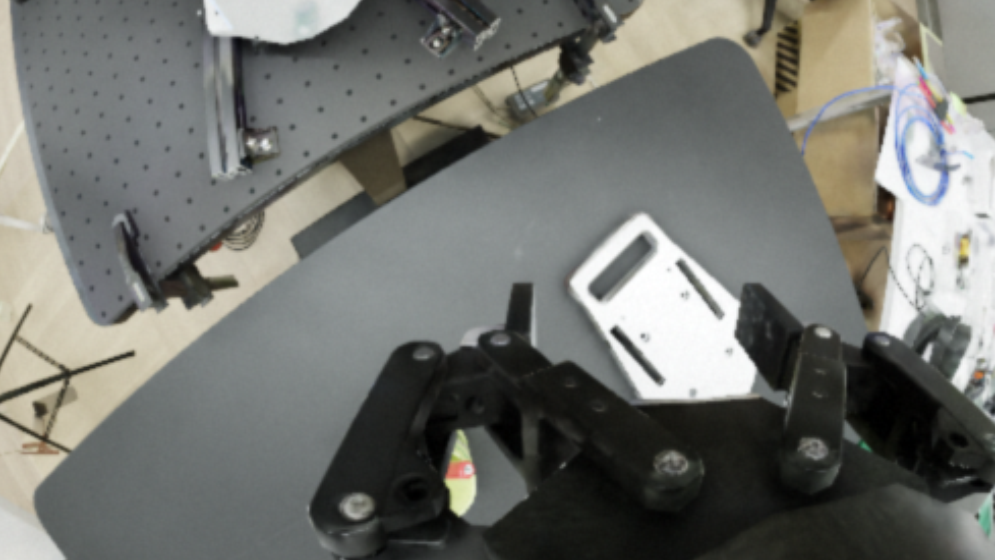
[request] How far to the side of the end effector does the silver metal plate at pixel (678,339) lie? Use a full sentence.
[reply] The off-center distance of the silver metal plate at pixel (678,339) from the gripper centerline is 12.4 cm right.
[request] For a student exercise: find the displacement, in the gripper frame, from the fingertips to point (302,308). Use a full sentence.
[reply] I can touch point (302,308) with my fingertips by moving 29.6 cm left, 13.0 cm down and 26.8 cm forward.
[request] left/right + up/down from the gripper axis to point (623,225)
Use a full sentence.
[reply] The in-plane displacement from the gripper axis to point (623,225) amounts to 5.5 cm right and 7.2 cm down.
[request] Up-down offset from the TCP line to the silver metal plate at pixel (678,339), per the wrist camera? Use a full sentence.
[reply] In the gripper's frame, the silver metal plate at pixel (678,339) sits relative to its pointing line, up or down, at 20.2 cm down.
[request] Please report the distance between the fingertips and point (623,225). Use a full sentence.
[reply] The distance separating point (623,225) from the fingertips is 36.9 cm.
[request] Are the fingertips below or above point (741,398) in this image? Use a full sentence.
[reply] The fingertips appear above point (741,398) in the image.
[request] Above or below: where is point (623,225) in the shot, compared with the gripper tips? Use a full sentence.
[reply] Point (623,225) appears above the gripper tips in the shot.
